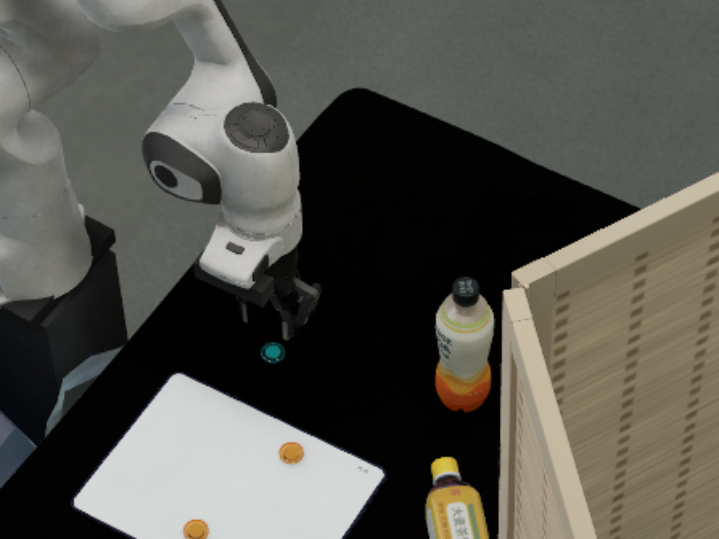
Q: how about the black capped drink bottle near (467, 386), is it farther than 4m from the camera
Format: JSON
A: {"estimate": false}
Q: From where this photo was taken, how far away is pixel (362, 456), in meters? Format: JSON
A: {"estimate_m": 2.77}
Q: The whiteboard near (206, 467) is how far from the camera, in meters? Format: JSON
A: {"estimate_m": 2.76}
